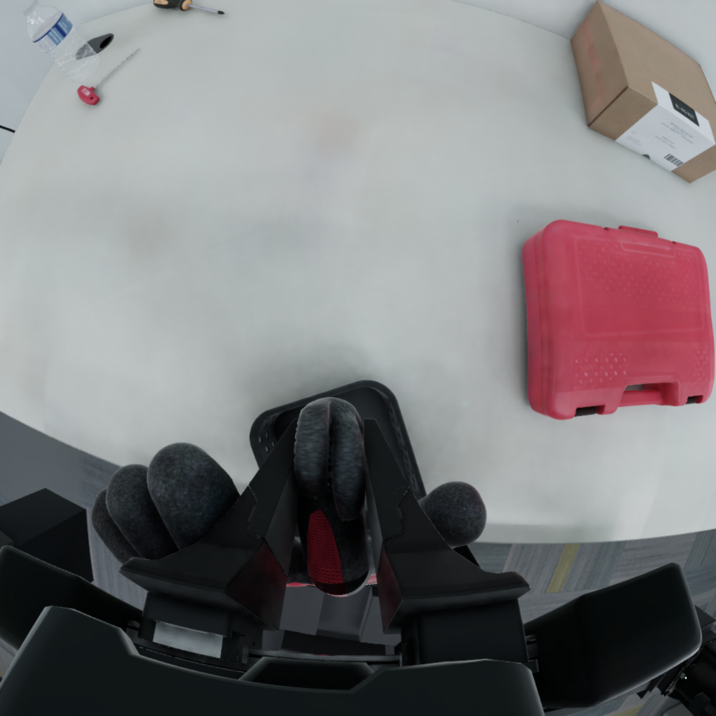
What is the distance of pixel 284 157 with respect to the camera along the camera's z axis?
0.37 m

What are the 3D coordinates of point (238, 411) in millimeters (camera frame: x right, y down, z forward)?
(-129, 57, 371)

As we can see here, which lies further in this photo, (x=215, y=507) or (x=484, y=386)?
(x=484, y=386)

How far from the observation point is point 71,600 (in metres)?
0.05

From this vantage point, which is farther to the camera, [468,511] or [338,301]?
[338,301]

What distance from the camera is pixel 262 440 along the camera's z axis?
0.33 meters

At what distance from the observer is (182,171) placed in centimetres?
37.2

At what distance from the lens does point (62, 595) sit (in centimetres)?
4.9

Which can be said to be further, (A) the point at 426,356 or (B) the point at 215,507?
(A) the point at 426,356

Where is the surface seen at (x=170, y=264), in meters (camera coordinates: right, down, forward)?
(-0.217, -0.108, 0.371)

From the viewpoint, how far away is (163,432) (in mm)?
370

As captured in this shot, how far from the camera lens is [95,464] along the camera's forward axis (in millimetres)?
1113

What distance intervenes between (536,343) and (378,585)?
310 millimetres

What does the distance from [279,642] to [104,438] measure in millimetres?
527

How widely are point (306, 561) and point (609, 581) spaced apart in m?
1.78

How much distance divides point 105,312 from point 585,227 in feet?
1.82

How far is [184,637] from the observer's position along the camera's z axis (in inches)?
2.45
